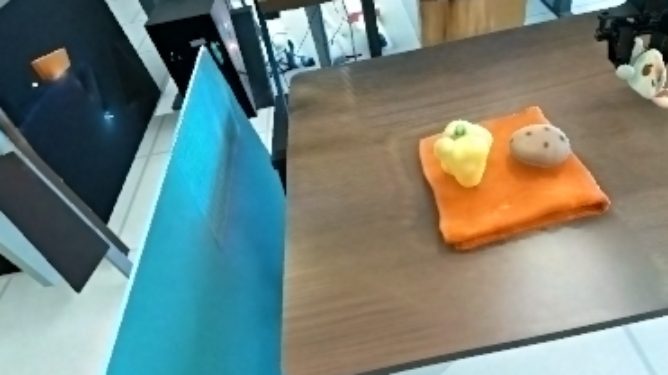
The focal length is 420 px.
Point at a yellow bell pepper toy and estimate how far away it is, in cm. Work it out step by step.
Location: (463, 137)
Endpoints: (453, 174), (471, 124)
Apparent size = √((471 − 453)² + (174 − 124)²) = 53 px
Real size ≈ 4.9 cm
Depth = focal length × real size / apparent size = 420 × 4.9 / 53 = 38.8 cm
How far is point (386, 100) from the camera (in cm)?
55.0
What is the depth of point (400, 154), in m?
0.473
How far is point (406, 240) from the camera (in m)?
0.390
